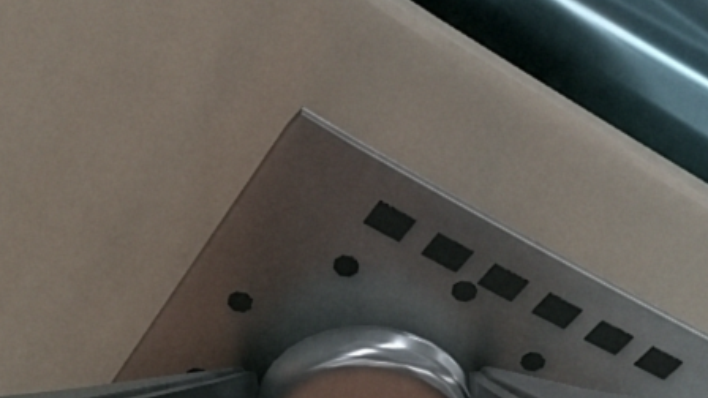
I need the actual distance from the surface at 544,112 to the surface at 399,376, not the on-screen one. I need it in inches.
1.2 inches

I need the actual distance from the surface at 528,78 to the surface at 522,158, not the on-screen one. I need it in inches.
0.3 inches

I need the actual distance from the surface at 610,261 to the surface at 120,98, not the on-screen one. I need it in inches.
1.9 inches

The surface at 647,381 — depth? I need it in inches.
4.0 inches

what depth is the surface at 544,112 at
I need it in inches.
3.3 inches

What's the z-distance of the surface at 522,158 from the camera? I need it in inches.
3.4 inches

